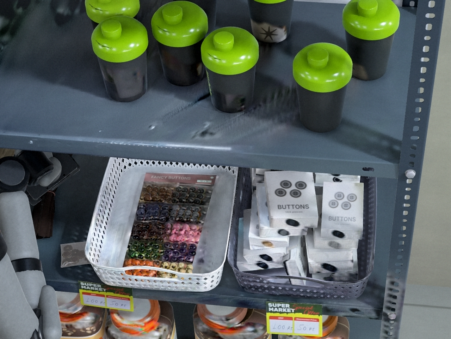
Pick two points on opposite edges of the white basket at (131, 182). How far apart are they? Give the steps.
True span ≈ 26.4 cm
Edges: (91, 220), (229, 230)
Span in pixels = √((229 − 91)² + (230 − 220)²) = 138 px
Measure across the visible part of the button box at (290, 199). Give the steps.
True span ≈ 8.8 cm
Edges: (266, 199), (316, 199)
Span in pixels = 316 − 266 = 50 px
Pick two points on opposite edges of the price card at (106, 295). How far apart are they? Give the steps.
True span ≈ 10.2 cm
Edges: (79, 292), (133, 299)
Span in pixels = √((133 − 79)² + (299 − 292)²) = 54 px
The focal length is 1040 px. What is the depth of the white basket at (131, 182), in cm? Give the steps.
Depth = focal length × true span ÷ span in pixels = 1040 × 26.4 ÷ 138 = 199.0 cm
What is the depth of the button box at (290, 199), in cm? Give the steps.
Depth = focal length × true span ÷ span in pixels = 1040 × 8.8 ÷ 50 = 183.0 cm
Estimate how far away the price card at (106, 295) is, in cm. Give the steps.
Depth = focal length × true span ÷ span in pixels = 1040 × 10.2 ÷ 54 = 196.4 cm
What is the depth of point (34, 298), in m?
1.69
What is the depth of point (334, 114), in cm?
160.3
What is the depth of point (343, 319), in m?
2.07
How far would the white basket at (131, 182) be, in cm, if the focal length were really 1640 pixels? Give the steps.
Depth = focal length × true span ÷ span in pixels = 1640 × 26.4 ÷ 138 = 313.7 cm
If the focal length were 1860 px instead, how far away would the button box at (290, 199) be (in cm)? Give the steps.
Depth = focal length × true span ÷ span in pixels = 1860 × 8.8 ÷ 50 = 327.4 cm
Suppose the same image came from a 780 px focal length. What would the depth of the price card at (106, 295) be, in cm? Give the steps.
Depth = focal length × true span ÷ span in pixels = 780 × 10.2 ÷ 54 = 147.3 cm
